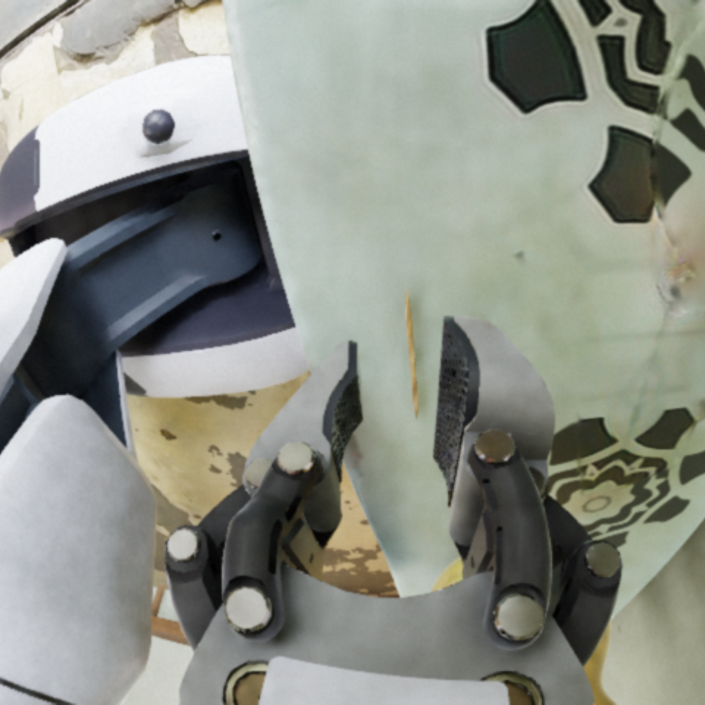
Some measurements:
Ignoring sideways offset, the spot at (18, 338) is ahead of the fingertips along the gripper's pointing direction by 2.6 in.
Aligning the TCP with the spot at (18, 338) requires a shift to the left.
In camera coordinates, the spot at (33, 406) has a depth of 8.2 in.
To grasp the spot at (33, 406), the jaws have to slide left.
